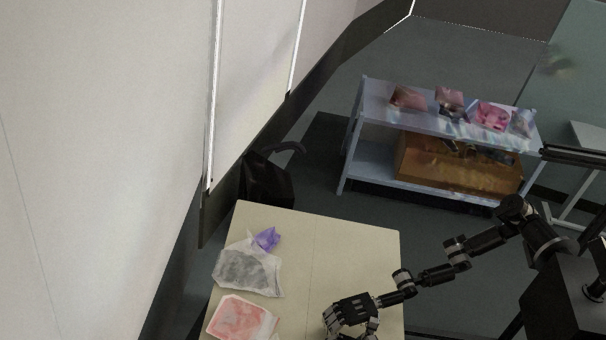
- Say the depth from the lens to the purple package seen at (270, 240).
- ~2.34 metres
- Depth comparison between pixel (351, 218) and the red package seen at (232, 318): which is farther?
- Pixel (351, 218)
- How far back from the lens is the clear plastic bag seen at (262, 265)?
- ~2.20 metres
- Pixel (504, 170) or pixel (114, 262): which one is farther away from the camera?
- Pixel (504, 170)
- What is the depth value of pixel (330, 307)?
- ~2.02 metres
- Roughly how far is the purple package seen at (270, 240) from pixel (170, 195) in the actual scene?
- ~0.50 metres
